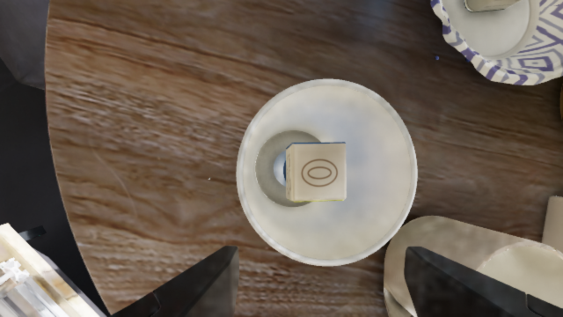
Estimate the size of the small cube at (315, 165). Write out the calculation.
Actual span ≈ 3.0 cm
Opposite edges: (315, 142), (316, 201)
Span in pixels = √((316 - 315)² + (201 - 142)²) = 59 px
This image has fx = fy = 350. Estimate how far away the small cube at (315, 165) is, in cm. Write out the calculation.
Distance from the camera = focal length × actual span / span in pixels = 350 × 3.0 / 59 = 17.8 cm
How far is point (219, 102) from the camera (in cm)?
27.2
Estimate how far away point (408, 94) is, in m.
0.292
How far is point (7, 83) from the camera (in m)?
1.197
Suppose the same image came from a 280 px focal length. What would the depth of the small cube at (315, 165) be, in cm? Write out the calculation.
Distance from the camera = focal length × actual span / span in pixels = 280 × 3.0 / 59 = 14.2 cm
